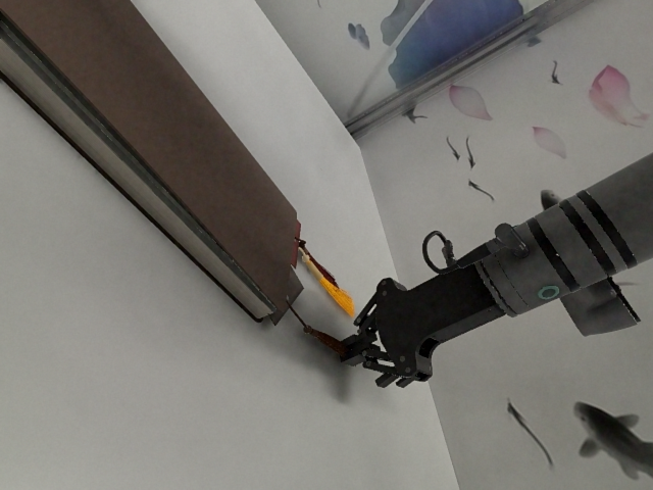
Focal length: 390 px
Prompt: How far is the brown journal seen at (100,68) from where the picture was taken, in inches?
Response: Along the camera's viewing axis, the brown journal seen at (100,68) is 8.0 inches out.

Prompt: How far into the scene is the bookmark seen at (334,343), counting from the camera, in inches?
Response: By my estimate, the bookmark seen at (334,343) is 13.2 inches from the camera.

Prompt: From the viewpoint of this shot, is the point at (356,159) under 20 inches away?
Response: no

